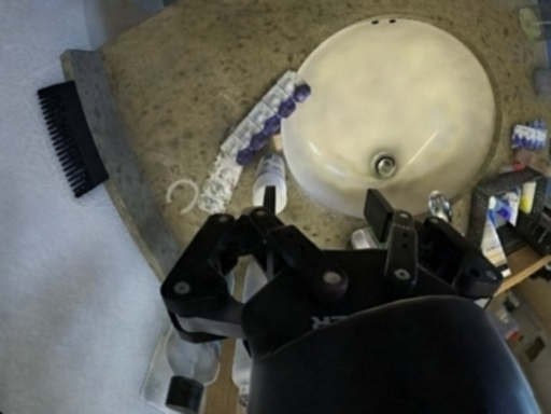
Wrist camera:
(1) Does the comb near [92, 164] sit beyond the 42 cm mark from the camera? Reply YES or NO.
Solution: NO
(2) Let me know the depth of the small bottle near [265, 163]. (Unit: centimeters)
Solution: about 29.9 cm
(3) Camera distance of the point at [525, 100] (centimeters)?
Solution: about 26.7 cm
(4) the depth at the point at [412, 16] (centimeters)?
Solution: about 24.3 cm
(5) How far from the camera would you say the point at [203, 92] is (centimeters)?
Solution: about 30.1 cm
